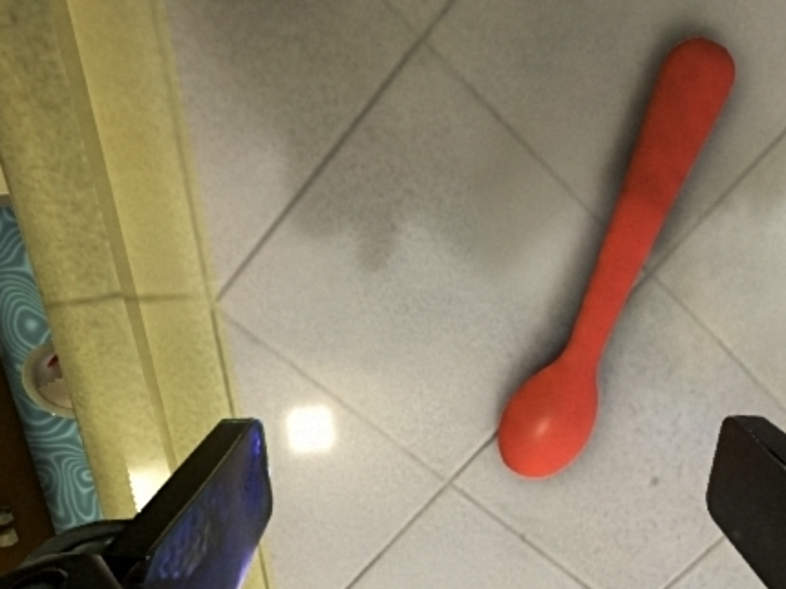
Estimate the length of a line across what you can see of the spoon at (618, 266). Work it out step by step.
True size ≈ 15.5 cm
Opposite edges: (522, 476), (720, 46)
Apparent size = √((720 − 522)² + (476 − 46)²) = 473 px
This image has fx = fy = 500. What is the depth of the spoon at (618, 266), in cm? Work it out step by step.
Depth = focal length × true size / apparent size = 500 × 15.5 / 473 = 16.4 cm
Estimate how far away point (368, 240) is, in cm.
16.8
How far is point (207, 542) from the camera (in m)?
0.07
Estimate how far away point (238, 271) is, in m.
0.17
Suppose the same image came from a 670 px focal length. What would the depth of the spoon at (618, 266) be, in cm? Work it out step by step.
Depth = focal length × true size / apparent size = 670 × 15.5 / 473 = 22.0 cm
